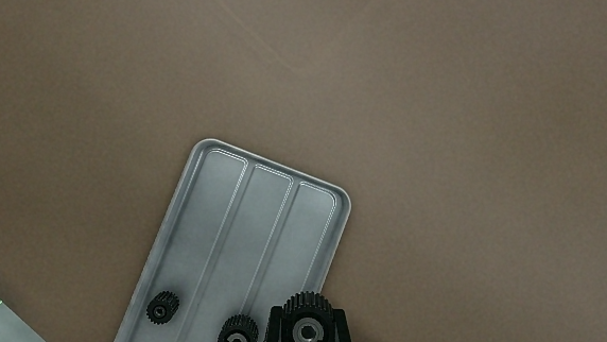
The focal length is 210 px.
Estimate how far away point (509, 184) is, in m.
0.193
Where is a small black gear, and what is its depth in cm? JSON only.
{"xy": [169, 307], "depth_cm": 17.3}
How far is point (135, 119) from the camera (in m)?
0.186
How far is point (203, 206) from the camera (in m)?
0.183
